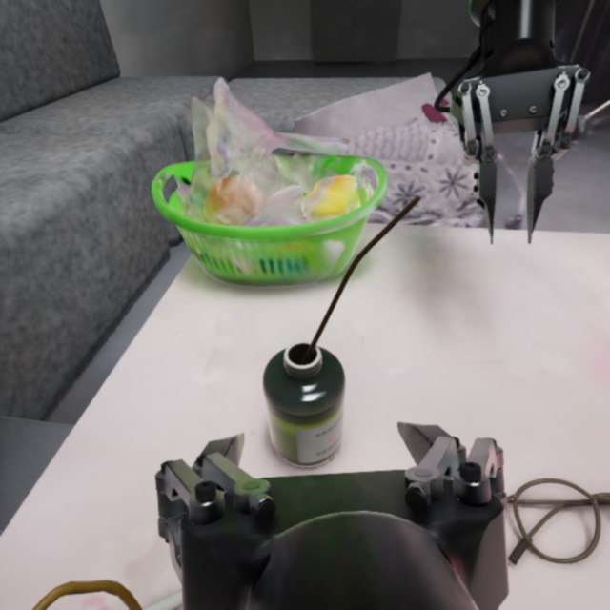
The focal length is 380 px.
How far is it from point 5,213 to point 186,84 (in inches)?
46.76

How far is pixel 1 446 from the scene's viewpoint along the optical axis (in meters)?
0.555

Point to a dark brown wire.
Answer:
(384, 230)

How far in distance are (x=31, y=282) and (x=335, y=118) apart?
32.45 inches

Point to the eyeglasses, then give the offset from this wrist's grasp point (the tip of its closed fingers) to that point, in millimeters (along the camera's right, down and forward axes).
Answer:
(516, 552), offset (126, 85, 19)

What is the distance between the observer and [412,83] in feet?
4.302

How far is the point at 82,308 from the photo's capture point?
0.949m

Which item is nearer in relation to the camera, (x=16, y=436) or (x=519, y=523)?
(x=519, y=523)

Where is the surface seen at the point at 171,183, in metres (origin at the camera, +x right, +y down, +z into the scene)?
(-0.466, -0.423, 1.329)

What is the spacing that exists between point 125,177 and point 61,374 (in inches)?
21.86

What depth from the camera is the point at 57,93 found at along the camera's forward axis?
4.867 feet

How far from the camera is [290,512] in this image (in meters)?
0.110

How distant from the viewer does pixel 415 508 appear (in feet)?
0.354

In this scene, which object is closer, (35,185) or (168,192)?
(35,185)

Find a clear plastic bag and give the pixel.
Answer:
(236,148)

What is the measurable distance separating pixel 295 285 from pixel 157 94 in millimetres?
1443

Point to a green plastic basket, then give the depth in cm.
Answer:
[264, 246], 41.5 cm

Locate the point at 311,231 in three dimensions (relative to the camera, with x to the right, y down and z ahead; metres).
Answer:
(0.006, -0.076, 0.393)

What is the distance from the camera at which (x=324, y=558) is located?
0.232 ft

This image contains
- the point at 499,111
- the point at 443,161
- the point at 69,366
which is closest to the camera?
the point at 499,111

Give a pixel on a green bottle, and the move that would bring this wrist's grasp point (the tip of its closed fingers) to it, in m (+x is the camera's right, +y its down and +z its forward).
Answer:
(289,403), offset (-0.020, -0.009, 0.023)

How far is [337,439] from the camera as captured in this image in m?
0.291
